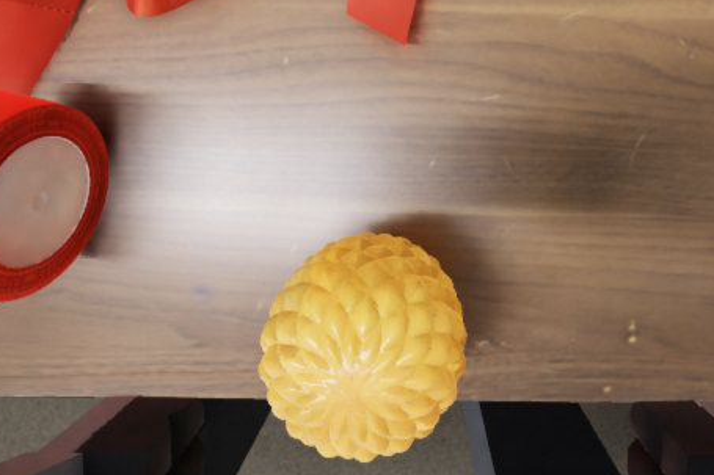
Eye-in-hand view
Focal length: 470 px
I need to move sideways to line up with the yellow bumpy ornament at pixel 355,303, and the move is 2 cm to the left.
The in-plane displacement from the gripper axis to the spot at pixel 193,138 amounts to 12 cm to the left and 5 cm up.
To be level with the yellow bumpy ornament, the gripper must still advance 8 cm.
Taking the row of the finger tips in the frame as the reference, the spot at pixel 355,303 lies above it.
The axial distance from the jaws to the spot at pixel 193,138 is 17 cm.
